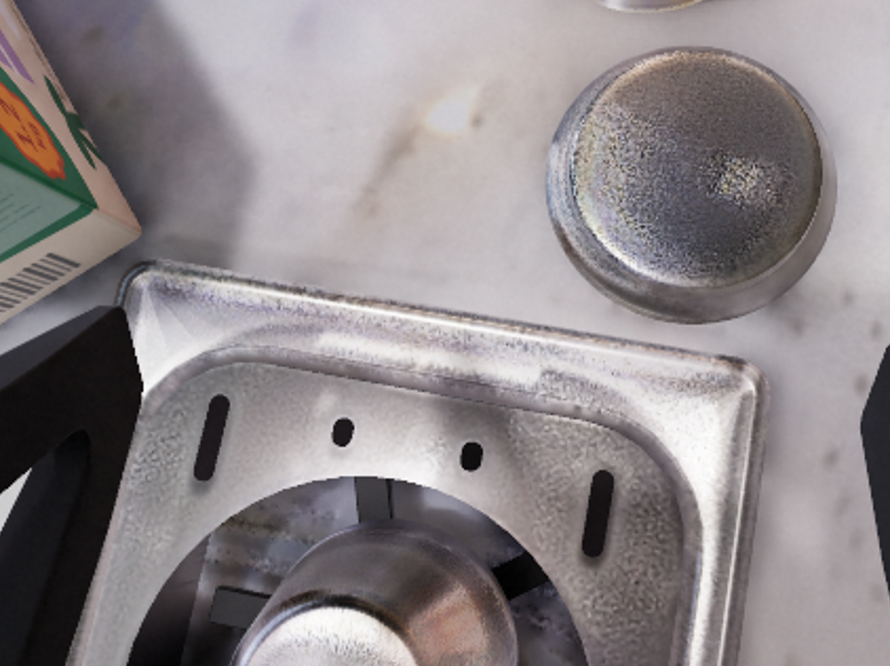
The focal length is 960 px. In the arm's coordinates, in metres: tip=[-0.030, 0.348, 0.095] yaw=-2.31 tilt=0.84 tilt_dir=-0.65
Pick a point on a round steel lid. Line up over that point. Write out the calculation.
Round steel lid: at (671, 222)
Going straight down, the gripper lands at: (546, 412)
Error right in the image ≈ 0.028 m
Error up in the image ≈ 0.044 m
Image right, in the arm's axes = (cos(yaw), sin(yaw)) = (cos(-2.31), sin(-2.31)) = (-0.674, -0.739)
Image up, in the arm's axes = (-sin(yaw), cos(yaw)) = (0.739, -0.674)
Move = error right × image right + error up × image up = 0.028 × (-0.674, -0.739) + 0.044 × (0.739, -0.674) = (0.014, -0.050) m
Target = tip + move = (-0.030, 0.348) + (0.014, -0.050) = (-0.016, 0.298) m
Length of the move = √(0.014² + (-0.050)²) = 0.052 m
Already lined up (within 0.02 m)? 0.052 ≥ 0.02, so no
